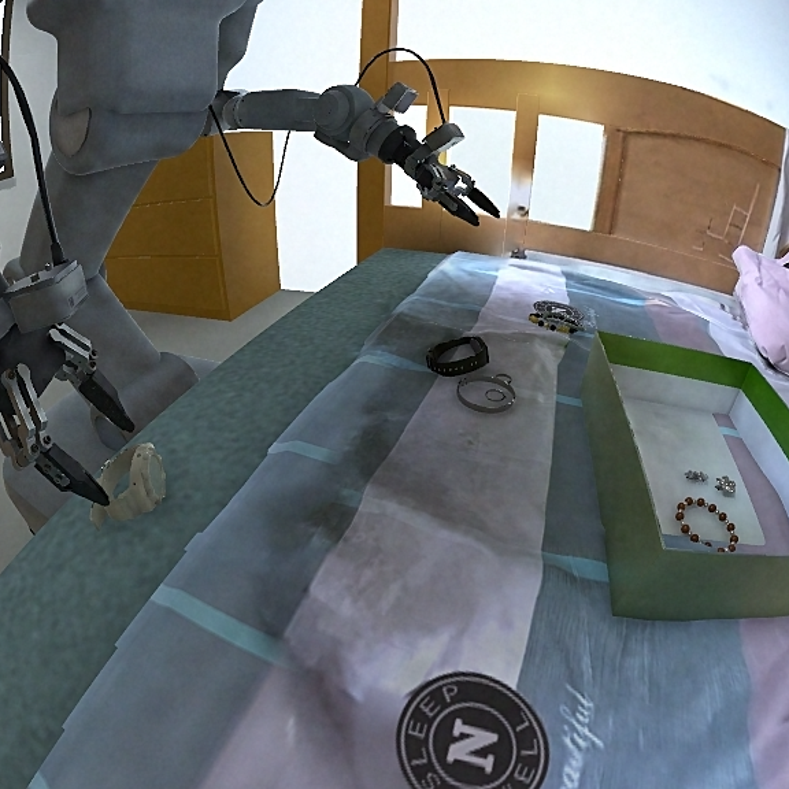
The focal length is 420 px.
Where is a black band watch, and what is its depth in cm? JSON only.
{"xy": [467, 362], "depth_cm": 43.5}
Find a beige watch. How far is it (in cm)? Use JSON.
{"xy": [144, 481], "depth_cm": 25.7}
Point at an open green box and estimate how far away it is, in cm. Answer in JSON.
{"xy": [682, 389], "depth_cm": 39.7}
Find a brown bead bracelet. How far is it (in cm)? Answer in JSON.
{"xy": [730, 529], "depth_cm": 25.5}
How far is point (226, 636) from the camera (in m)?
0.194
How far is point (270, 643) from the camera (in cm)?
19.4
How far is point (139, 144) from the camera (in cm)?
38.1
